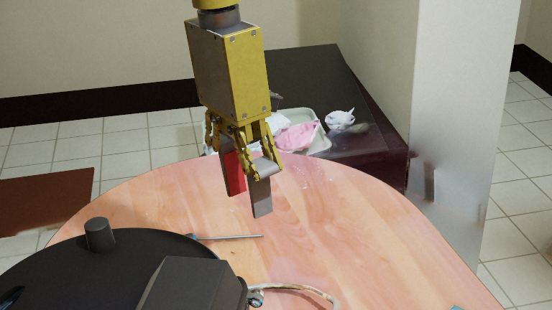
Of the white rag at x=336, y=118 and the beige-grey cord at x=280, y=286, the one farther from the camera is the white rag.
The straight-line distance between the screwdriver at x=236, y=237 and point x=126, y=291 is 26 centimeters.
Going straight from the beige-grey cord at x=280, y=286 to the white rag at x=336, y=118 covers 55 centimeters.
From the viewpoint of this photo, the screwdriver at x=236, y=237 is 95 centimeters away.
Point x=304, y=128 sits 125 centimeters from the camera.
